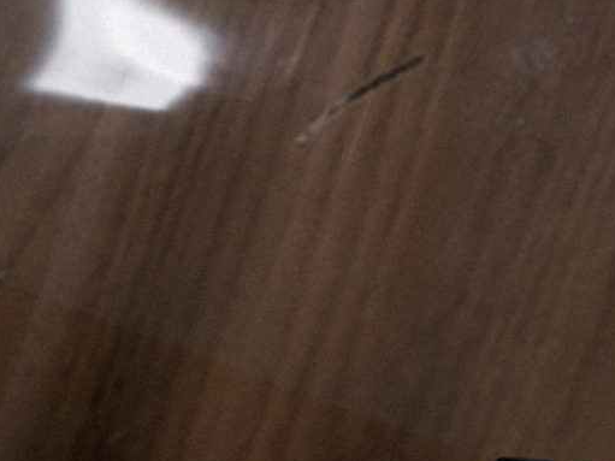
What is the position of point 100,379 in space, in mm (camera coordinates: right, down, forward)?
(-54, 39, 193)

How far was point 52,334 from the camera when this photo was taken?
0.19 m

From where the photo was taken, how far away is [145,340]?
0.635 ft

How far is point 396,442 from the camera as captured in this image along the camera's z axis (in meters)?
0.21

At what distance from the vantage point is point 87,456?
195 mm

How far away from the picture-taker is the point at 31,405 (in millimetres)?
189

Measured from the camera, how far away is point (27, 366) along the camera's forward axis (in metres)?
0.19

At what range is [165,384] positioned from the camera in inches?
7.75

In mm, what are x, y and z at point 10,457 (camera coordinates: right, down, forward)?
(-78, 60, 190)

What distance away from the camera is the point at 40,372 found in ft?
0.62

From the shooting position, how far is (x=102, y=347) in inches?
7.53
